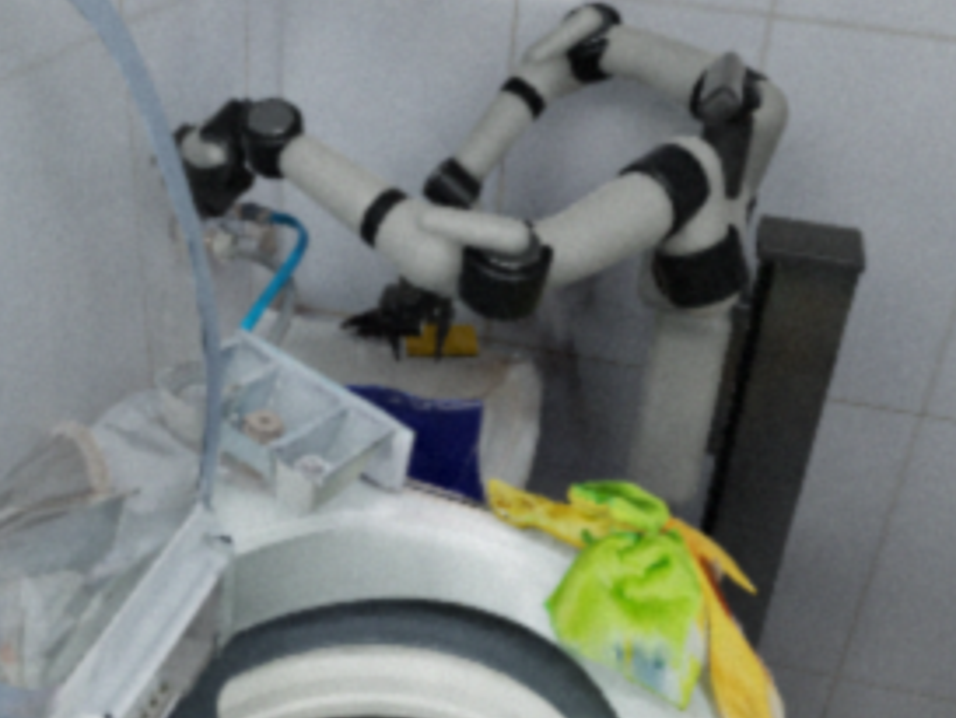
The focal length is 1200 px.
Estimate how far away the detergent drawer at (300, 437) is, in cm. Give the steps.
Real size: about 13.1 cm
Edges: (271, 486), (333, 382)
Apparent size = sqrt((333 - 271)^2 + (486 - 382)^2) = 121 px
Distance from the camera = focal length * real size / apparent size = 1200 * 13.1 / 121 = 129.9 cm
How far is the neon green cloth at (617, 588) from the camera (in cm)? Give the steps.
Real size: about 15.0 cm
Edges: (563, 576), (703, 607)
Apparent size = sqrt((703 - 563)^2 + (607 - 576)^2) = 143 px
Distance from the camera = focal length * real size / apparent size = 1200 * 15.0 / 143 = 125.9 cm
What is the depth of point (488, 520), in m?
1.296
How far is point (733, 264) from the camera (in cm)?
130.8
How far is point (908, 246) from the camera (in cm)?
178.7
